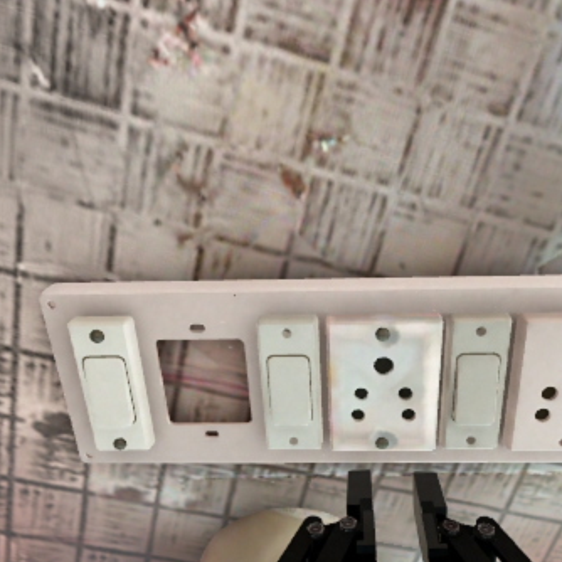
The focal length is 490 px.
1. Does the width of the white switch module located at (475, 364) exceed 4cm?
No.
2. Estimate the distance that separates the white switch module located at (475, 364) and the white socket module located at (399, 369). I need it in cm.
It comes to 2.8cm.
